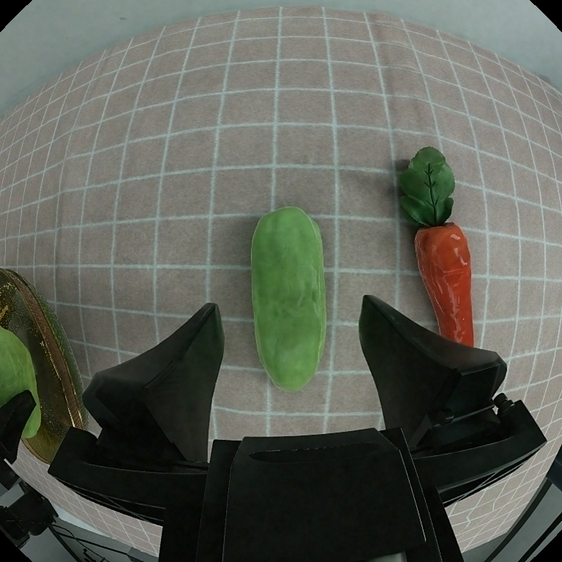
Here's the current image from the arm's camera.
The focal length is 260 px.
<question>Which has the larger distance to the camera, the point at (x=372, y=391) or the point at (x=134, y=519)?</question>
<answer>The point at (x=134, y=519)</answer>
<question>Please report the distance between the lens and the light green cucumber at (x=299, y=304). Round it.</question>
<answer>About 14 cm</answer>
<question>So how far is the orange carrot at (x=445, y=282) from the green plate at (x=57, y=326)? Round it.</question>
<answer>About 32 cm</answer>
